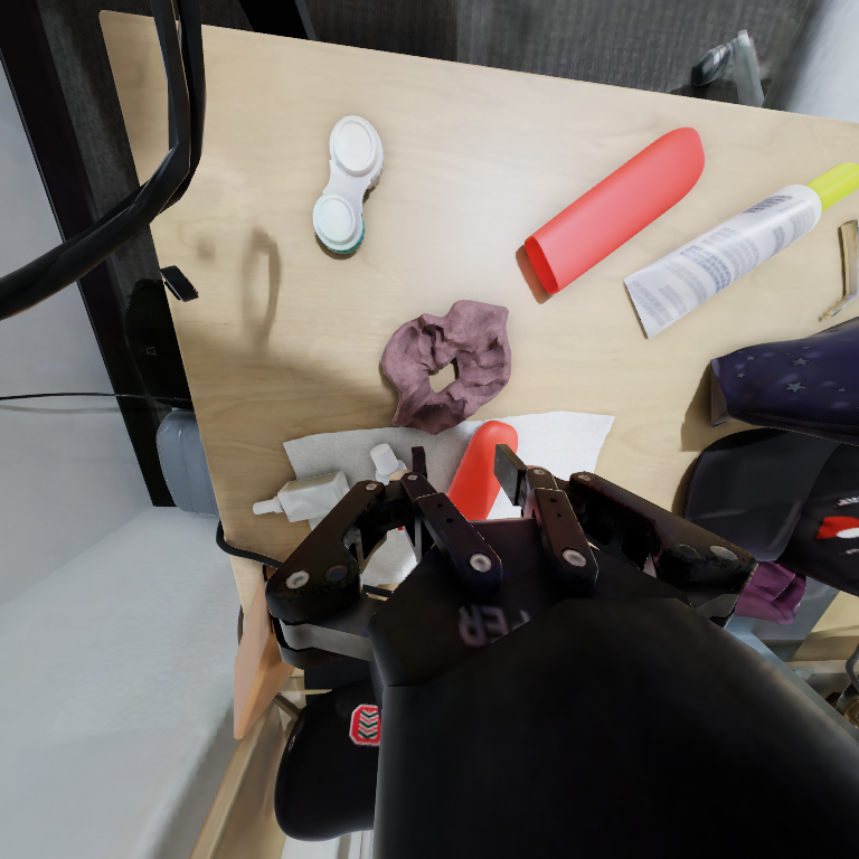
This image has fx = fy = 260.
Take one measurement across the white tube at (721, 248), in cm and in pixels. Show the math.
Real size ≈ 4.0 cm
Edges: (709, 230), (740, 277)
Size in pixels = sqrt((740 - 709)^2 + (277 - 230)^2) = 56 px
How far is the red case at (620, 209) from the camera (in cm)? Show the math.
Real size ≈ 4.0 cm
Edges: (600, 182), (637, 232)
Size in pixels = sqrt((637 - 600)^2 + (232 - 182)^2) = 62 px
Depth = focal length * real size / size in pixels = 260 * 4.0 / 62 = 16.8 cm
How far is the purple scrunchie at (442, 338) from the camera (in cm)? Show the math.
Real size ≈ 9.2 cm
Edges: (388, 379), (511, 355)
Size in pixels = sqrt((511 - 388)^2 + (379 - 355)^2) = 125 px
Depth = focal length * real size / size in pixels = 260 * 9.2 / 125 = 19.1 cm
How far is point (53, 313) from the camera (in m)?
0.68
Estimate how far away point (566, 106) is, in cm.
16.2
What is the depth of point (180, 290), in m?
0.07
